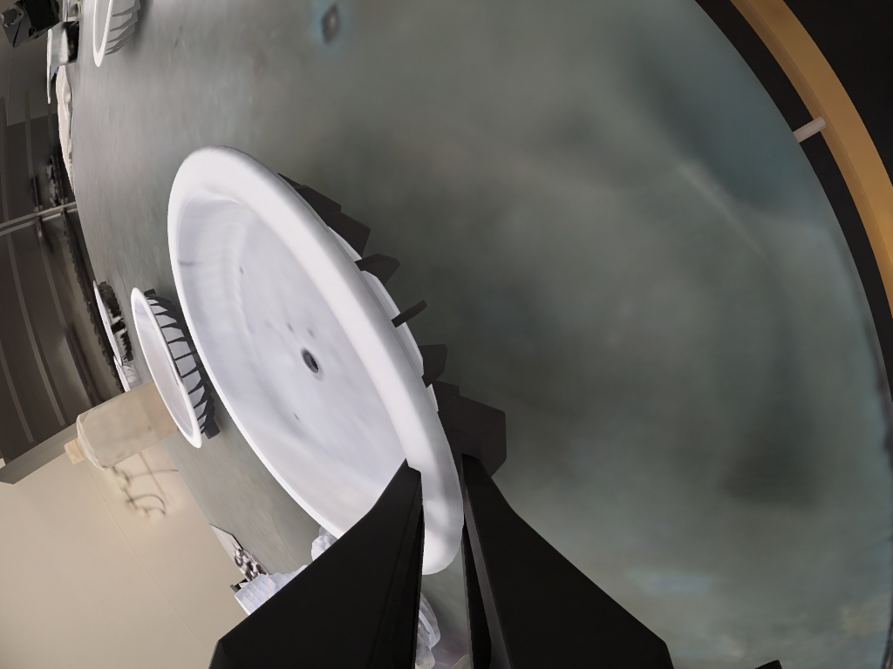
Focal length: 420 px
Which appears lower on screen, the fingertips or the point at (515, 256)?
In the photo, the fingertips appear lower than the point at (515, 256).
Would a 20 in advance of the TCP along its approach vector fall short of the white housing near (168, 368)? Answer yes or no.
no
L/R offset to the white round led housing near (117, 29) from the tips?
10.4 in to the left, approximately.
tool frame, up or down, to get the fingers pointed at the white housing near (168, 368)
The gripper should go down.
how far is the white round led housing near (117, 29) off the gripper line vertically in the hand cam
About 8.2 in up.
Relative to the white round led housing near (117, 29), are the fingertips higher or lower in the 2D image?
The fingertips are lower in the 2D image.
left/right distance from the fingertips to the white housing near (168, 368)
It's 12.0 in to the left.
